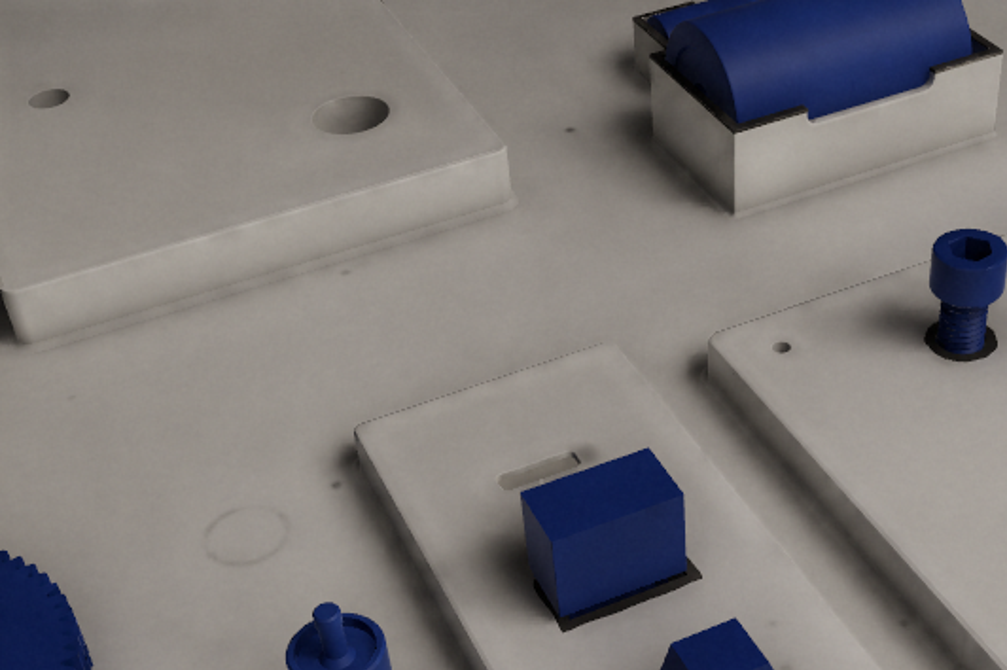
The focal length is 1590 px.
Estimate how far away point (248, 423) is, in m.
0.29
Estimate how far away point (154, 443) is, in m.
0.29
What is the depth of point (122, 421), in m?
0.29
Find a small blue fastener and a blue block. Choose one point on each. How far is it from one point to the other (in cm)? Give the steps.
Small blue fastener: pixel (958, 286), depth ~ 26.9 cm
Blue block: pixel (600, 519), depth ~ 23.0 cm
Offset in the image plane ~ 7.1 cm
Depth offset = 26.9 - 23.0 = 3.9 cm
Distance = sqrt(offset in the image plane**2 + depth offset**2) = sqrt(7.1**2 + 3.9**2) = 8.1 cm
